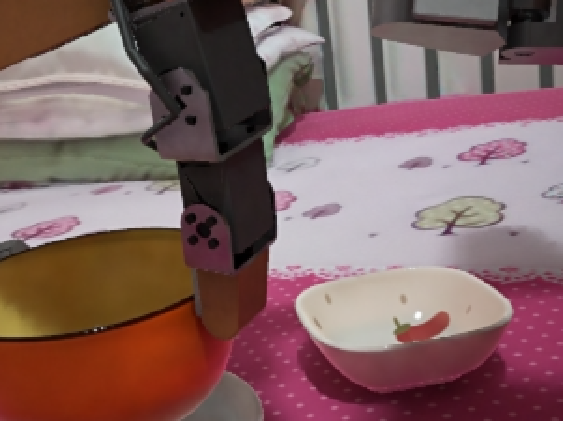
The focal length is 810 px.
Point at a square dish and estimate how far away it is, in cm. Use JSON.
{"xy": [371, 311], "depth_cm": 47.6}
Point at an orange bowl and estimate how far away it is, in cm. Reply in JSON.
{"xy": [27, 319], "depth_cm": 40.4}
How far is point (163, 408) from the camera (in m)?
0.32
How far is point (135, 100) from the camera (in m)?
1.00
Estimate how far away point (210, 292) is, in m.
0.30
